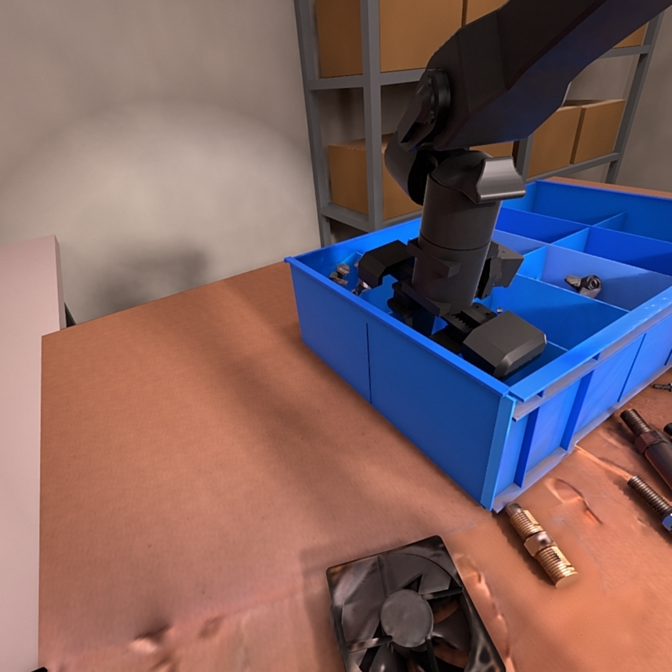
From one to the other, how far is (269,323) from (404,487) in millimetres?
373

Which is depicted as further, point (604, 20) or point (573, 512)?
point (573, 512)

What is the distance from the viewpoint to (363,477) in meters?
0.39

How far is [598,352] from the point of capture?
0.31 metres

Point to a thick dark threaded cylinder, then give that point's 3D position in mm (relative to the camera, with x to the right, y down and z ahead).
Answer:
[658, 457], at (295, 111, 362)

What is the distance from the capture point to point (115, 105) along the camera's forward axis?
1197mm

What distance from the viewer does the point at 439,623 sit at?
0.922ft

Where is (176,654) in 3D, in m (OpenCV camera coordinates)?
(-0.114, 0.228, 0.284)

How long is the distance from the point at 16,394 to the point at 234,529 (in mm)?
421

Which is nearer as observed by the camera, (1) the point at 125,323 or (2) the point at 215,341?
(2) the point at 215,341

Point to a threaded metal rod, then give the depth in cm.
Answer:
[636,485], 34.8 cm

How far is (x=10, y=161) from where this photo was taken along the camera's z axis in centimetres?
112.5

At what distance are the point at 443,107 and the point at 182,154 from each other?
1.34 meters

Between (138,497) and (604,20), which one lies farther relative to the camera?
(138,497)

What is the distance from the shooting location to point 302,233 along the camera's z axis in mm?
1723

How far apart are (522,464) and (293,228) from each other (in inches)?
59.06

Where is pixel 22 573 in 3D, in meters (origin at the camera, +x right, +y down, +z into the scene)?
(-0.272, 0.207, 0.344)

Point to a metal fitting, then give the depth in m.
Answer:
(592, 287), 0.495 m

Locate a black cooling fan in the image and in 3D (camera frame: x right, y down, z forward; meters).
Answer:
(371, 600), at (0.025, 0.188, 0.282)

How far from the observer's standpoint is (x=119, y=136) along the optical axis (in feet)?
4.05

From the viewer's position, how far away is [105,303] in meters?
1.42

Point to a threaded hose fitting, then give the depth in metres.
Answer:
(525,524), 0.322 metres
